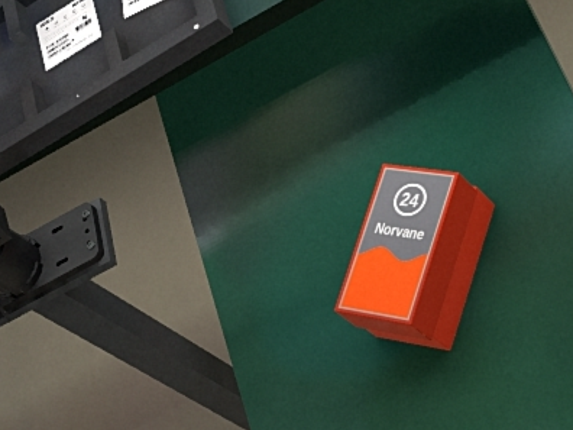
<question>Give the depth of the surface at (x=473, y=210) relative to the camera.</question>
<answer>roughly 5.3ft</answer>
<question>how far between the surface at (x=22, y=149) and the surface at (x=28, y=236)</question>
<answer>roughly 0.4ft</answer>
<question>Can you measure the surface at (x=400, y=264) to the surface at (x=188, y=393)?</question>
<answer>roughly 1.4ft</answer>
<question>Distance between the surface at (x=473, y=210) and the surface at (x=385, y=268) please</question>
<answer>roughly 0.4ft</answer>
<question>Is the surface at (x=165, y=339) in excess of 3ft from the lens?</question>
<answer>yep</answer>
